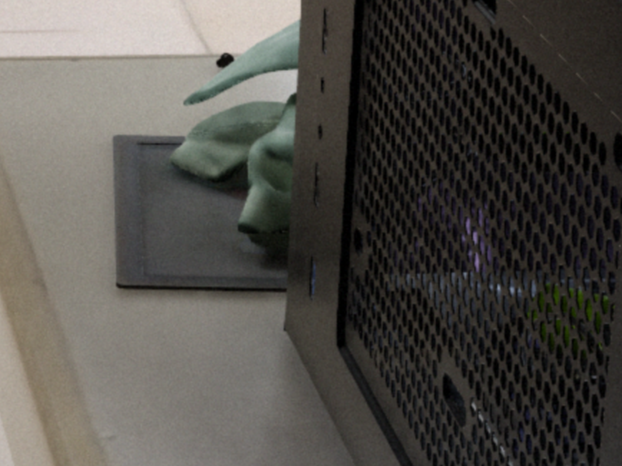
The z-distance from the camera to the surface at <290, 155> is 1020 millimetres.
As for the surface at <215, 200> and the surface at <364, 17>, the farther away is the surface at <215, 200>.
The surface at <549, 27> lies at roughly 657 millimetres from the camera.
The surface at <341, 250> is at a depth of 868 millimetres.
